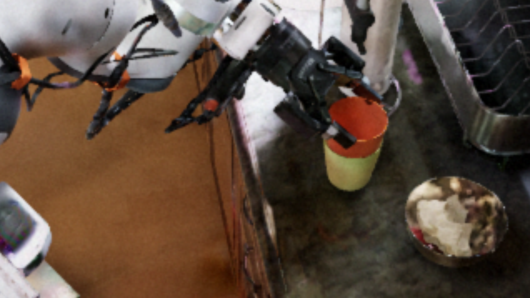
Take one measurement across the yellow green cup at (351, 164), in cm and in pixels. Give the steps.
True span ~ 6.2 cm
Edges: (326, 165), (374, 164)
Apparent span = sqrt((374 - 326)**2 + (165 - 164)**2) = 48 px
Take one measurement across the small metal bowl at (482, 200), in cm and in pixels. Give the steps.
True span ~ 11.8 cm
Edges: (418, 185), (488, 254)
Apparent span = sqrt((488 - 418)**2 + (254 - 185)**2) = 98 px
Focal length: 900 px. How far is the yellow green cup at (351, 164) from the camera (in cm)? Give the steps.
Depth = focal length * true span / apparent span = 900 * 6.2 / 48 = 116.2 cm
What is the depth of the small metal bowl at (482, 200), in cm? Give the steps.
Depth = focal length * true span / apparent span = 900 * 11.8 / 98 = 108.4 cm
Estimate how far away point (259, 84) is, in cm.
136.3
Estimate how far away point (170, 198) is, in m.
2.379
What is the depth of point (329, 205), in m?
1.206
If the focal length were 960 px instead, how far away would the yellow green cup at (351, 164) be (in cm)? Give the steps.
Depth = focal length * true span / apparent span = 960 * 6.2 / 48 = 124.0 cm
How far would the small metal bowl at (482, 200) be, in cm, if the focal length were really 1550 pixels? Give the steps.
Depth = focal length * true span / apparent span = 1550 * 11.8 / 98 = 186.6 cm
